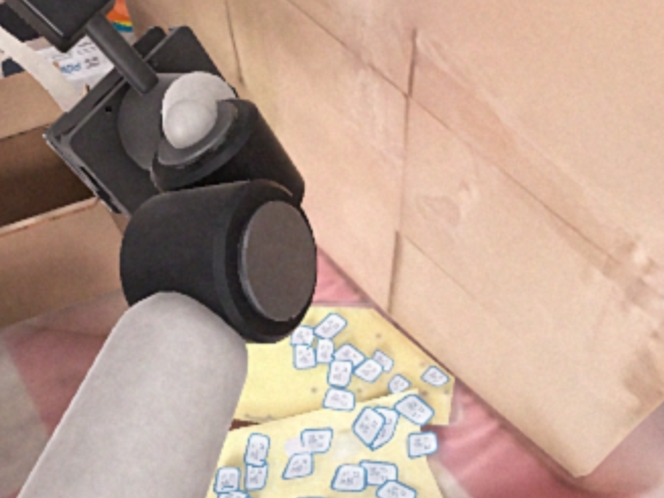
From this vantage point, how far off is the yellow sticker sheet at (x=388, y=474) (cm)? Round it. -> approx. 57 centimeters
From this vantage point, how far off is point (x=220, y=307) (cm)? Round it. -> approx. 24 centimeters
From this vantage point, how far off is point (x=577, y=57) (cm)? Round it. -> approx. 30 centimeters
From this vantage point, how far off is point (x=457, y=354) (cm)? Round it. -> approx. 59 centimeters
